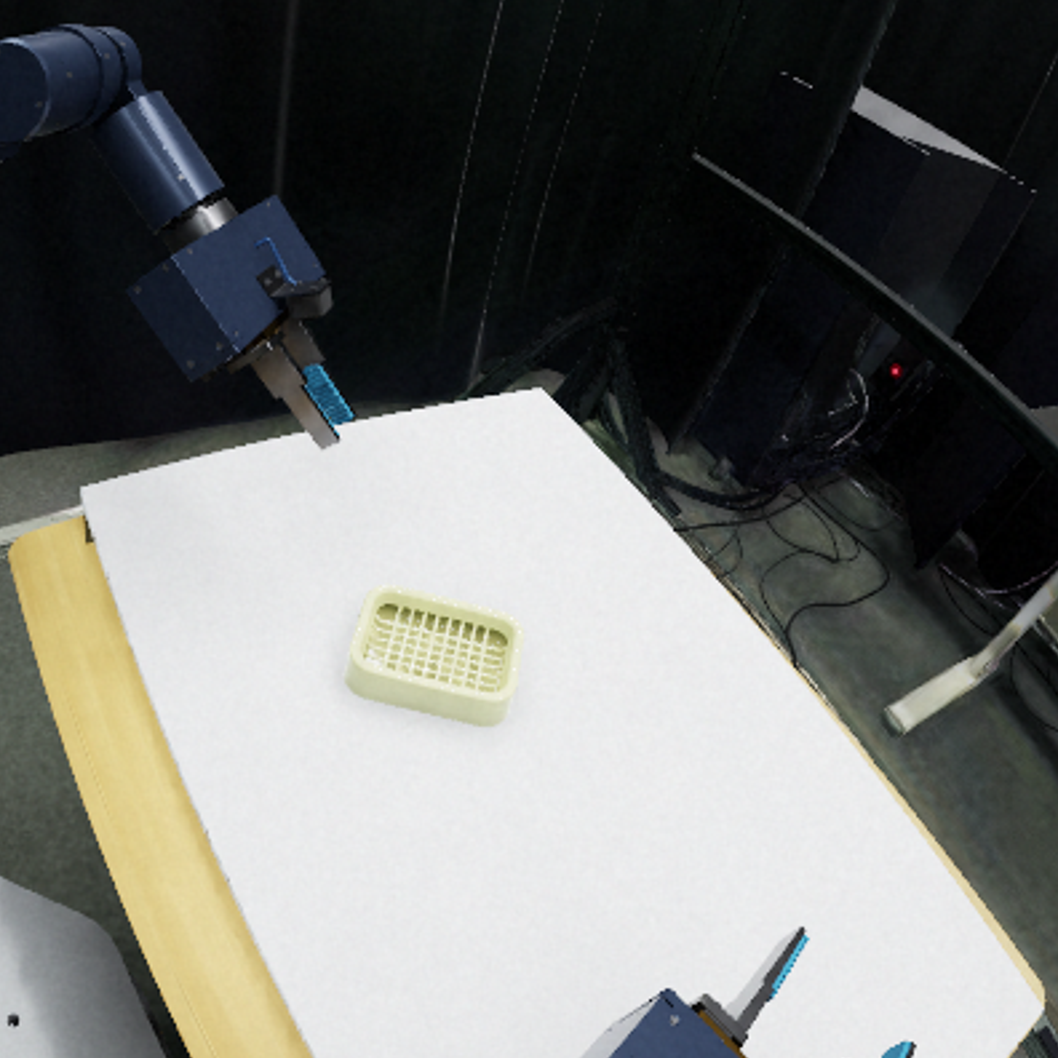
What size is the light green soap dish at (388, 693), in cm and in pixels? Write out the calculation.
Real size ≈ 12.1 cm
Edges: (353, 634), (517, 675)
Size in pixels = √((517 - 353)² + (675 - 634)²) = 169 px
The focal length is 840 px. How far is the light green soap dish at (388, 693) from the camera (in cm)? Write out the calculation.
Distance from the camera = focal length · real size / size in pixels = 840 · 12.1 / 169 = 60.1 cm
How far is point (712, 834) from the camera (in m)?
0.59
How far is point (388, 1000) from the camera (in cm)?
47.3
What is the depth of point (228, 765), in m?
0.55
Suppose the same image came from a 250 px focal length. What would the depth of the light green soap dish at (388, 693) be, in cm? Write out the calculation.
Distance from the camera = focal length · real size / size in pixels = 250 · 12.1 / 169 = 17.9 cm
